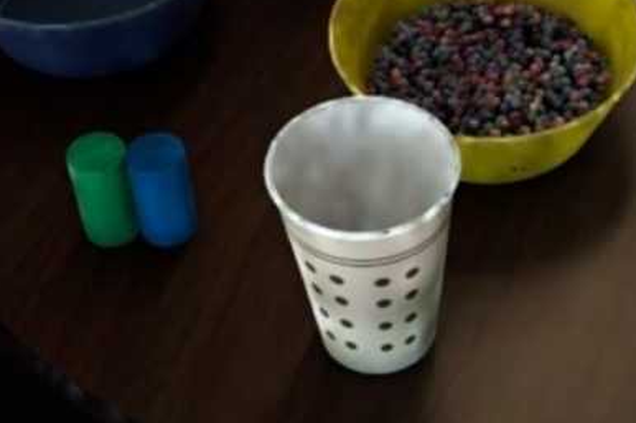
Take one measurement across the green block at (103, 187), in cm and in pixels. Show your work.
Actual span ≈ 6.3 cm
Edge pixels: (90, 133), (118, 245)
Apparent span = √((118 - 90)² + (245 - 133)²) = 115 px
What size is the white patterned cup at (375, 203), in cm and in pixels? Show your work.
Actual span ≈ 13.5 cm
Edge pixels: (337, 98), (428, 348)
Apparent span = √((428 - 337)² + (348 - 98)²) = 266 px
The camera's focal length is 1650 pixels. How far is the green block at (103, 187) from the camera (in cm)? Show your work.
Depth = focal length · actual span / apparent span = 1650 · 6.3 / 115 = 90.4 cm
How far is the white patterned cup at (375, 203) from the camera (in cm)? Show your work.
Depth = focal length · actual span / apparent span = 1650 · 13.5 / 266 = 83.7 cm
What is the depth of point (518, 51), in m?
0.94
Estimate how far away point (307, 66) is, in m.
0.97
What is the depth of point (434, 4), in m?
0.97
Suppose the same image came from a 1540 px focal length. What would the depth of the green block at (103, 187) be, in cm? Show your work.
Depth = focal length · actual span / apparent span = 1540 · 6.3 / 115 = 84.4 cm
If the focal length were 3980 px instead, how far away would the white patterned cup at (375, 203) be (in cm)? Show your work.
Depth = focal length · actual span / apparent span = 3980 · 13.5 / 266 = 202.0 cm
